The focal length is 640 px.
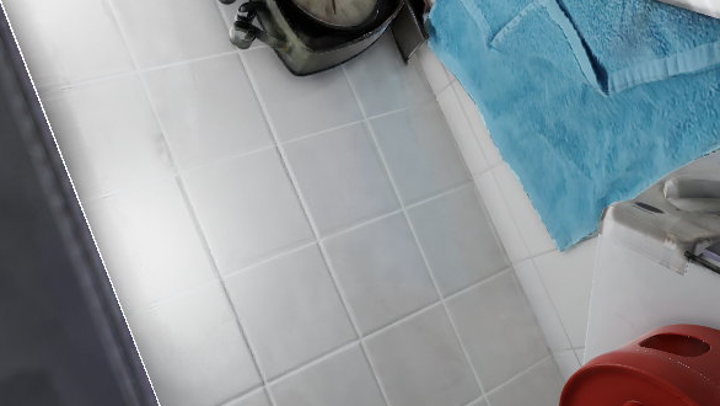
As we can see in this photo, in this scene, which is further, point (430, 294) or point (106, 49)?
point (430, 294)

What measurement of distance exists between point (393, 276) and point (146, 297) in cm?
26.0

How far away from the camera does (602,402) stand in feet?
1.187

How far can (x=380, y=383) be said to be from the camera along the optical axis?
64.8 centimetres

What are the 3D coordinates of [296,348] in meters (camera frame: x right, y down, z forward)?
(-0.062, 0.143, 0.619)

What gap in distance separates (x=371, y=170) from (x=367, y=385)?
23.4 centimetres

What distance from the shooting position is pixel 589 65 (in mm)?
589

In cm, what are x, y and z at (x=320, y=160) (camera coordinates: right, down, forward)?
(-4.4, -4.5, 69.6)

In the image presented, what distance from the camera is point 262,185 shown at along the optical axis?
656 millimetres

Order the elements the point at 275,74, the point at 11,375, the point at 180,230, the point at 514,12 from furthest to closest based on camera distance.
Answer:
the point at 275,74, the point at 514,12, the point at 180,230, the point at 11,375

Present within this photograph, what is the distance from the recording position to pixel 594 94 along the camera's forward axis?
59.8 centimetres

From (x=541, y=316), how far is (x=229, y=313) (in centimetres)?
37.0

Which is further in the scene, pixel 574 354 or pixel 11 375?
pixel 574 354

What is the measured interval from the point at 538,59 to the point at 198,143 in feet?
1.117

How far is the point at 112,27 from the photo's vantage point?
0.637m

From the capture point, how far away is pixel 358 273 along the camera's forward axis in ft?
2.213

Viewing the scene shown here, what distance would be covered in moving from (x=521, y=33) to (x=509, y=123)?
98mm

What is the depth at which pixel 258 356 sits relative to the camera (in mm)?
600

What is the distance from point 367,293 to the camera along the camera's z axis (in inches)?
26.48

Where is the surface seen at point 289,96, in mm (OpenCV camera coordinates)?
(-78, -115, 703)

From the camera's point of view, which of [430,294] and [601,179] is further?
[430,294]

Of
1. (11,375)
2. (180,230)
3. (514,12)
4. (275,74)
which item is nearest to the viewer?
(11,375)

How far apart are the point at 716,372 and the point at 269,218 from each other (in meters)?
0.427
